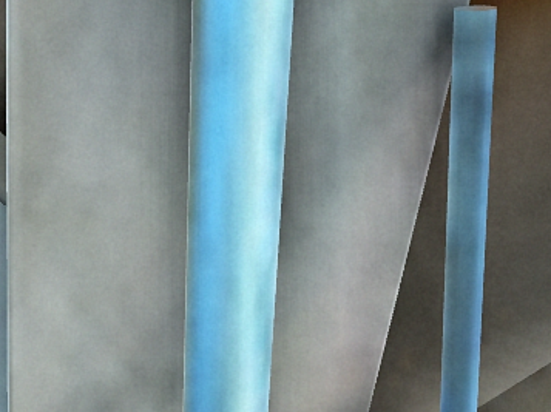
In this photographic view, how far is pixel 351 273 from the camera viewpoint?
0.313 ft

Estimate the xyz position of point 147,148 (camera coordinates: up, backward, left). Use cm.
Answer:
(0.5, -8.3, 1.1)

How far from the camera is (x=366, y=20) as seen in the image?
0.080 m

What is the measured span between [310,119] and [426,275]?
0.071 meters

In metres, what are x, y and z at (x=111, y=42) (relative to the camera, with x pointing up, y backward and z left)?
(0.013, -0.076, 0.013)

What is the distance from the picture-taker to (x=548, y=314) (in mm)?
159

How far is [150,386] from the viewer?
99mm

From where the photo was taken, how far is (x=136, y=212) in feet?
0.282

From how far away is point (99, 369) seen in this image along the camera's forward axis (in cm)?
9.6

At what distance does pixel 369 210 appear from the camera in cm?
9.1

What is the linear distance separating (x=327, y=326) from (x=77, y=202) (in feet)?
0.099

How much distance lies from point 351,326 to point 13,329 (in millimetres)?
34

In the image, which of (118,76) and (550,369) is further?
(550,369)

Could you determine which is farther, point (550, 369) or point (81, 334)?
point (550, 369)

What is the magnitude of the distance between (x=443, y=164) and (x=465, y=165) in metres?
0.057

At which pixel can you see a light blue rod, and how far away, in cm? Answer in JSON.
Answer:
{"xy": [241, 158], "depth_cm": 7.0}

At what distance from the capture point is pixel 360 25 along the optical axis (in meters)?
0.080
